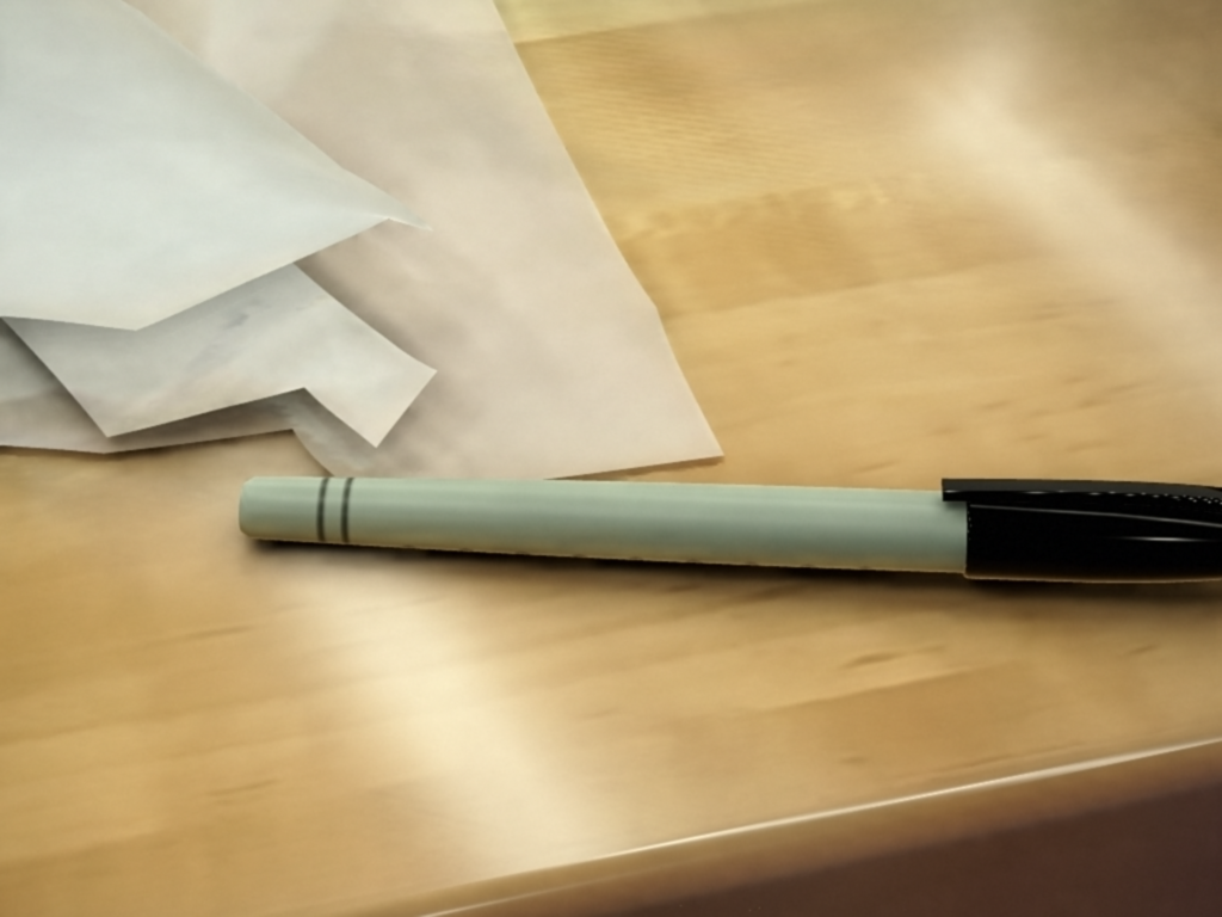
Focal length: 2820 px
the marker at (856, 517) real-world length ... 90 mm.
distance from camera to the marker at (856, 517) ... 345 mm.
